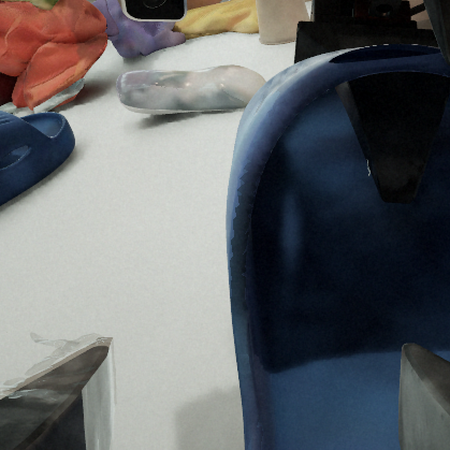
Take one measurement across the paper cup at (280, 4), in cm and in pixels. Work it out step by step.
Physical size ≈ 6.2 cm
Edge pixels: (256, 7), (304, 2)
Apparent size = √((304 − 256)² + (7 − 2)²) = 48 px
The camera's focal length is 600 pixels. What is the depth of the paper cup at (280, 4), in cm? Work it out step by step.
Depth = focal length × physical size / apparent size = 600 × 6.2 / 48 = 77.5 cm
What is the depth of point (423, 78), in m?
0.20
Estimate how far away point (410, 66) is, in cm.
12.5
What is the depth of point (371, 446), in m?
0.12
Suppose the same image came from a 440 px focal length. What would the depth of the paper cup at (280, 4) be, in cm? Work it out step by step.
Depth = focal length × physical size / apparent size = 440 × 6.2 / 48 = 56.8 cm
